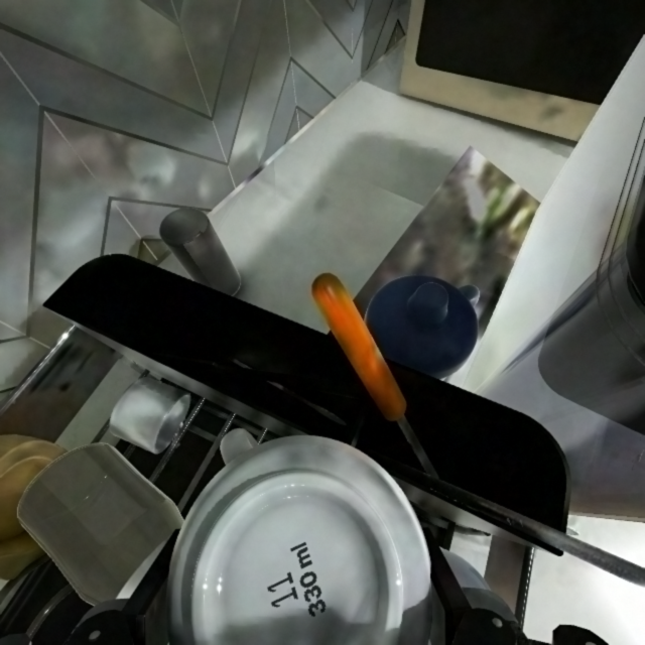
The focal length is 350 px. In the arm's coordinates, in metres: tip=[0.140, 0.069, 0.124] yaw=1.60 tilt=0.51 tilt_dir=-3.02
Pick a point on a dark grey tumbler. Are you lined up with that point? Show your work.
Dark grey tumbler: at (208, 256)
Going straight down, the gripper lands at: (324, 517)
Offset right in the picture: about -0.108 m
Offset up in the picture: about 0.220 m
Picture right, in the arm's axes = (cos(yaw), sin(yaw)) = (cos(1.60), sin(1.60)) = (-0.029, 1.000)
Picture up, in the arm's axes = (-sin(yaw), cos(yaw)) = (-1.000, -0.029)
Move = offset right * picture right + offset up * picture up = -0.108 * (-0.029, 1.000) + 0.220 * (-1.000, -0.029) = (-0.217, -0.114) m
New position = tip + move = (0.140, 0.069) + (-0.217, -0.114) = (-0.077, -0.045) m
Distance to move = sqrt((-0.217)^2 + (-0.114)^2) = 0.245 m
Lined up (within 0.02 m)? 0.245 >= 0.02, so no
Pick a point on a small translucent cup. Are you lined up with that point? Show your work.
Small translucent cup: at (146, 404)
Going straight down, the gripper lands at: (324, 517)
Offset right in the picture: about -0.121 m
Offset up in the picture: about 0.072 m
Picture right, in the arm's axes = (cos(yaw), sin(yaw)) = (cos(1.60), sin(1.60)) = (-0.029, 1.000)
Picture up, in the arm's axes = (-sin(yaw), cos(yaw)) = (-1.000, -0.029)
Move = offset right * picture right + offset up * picture up = -0.121 * (-0.029, 1.000) + 0.072 * (-1.000, -0.029) = (-0.068, -0.123) m
New position = tip + move = (0.140, 0.069) + (-0.068, -0.123) = (0.072, -0.054) m
Distance to move = sqrt((-0.068)^2 + (-0.123)^2) = 0.141 m
Lined up (within 0.02 m)? 0.141 >= 0.02, so no
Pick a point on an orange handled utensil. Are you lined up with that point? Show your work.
Orange handled utensil: at (362, 357)
Going straight down, the gripper lands at: (324, 517)
Offset right in the picture: about 0.026 m
Offset up in the picture: about 0.072 m
Picture right, in the arm's axes = (cos(yaw), sin(yaw)) = (cos(1.60), sin(1.60)) = (-0.029, 1.000)
Picture up, in the arm's axes = (-sin(yaw), cos(yaw)) = (-1.000, -0.029)
Move = offset right * picture right + offset up * picture up = 0.026 * (-0.029, 1.000) + 0.072 * (-1.000, -0.029) = (-0.073, 0.024) m
New position = tip + move = (0.140, 0.069) + (-0.073, 0.024) = (0.067, 0.093) m
Distance to move = sqrt((-0.073)^2 + 0.024^2) = 0.077 m
Lined up (within 0.02 m)? 0.077 >= 0.02, so no
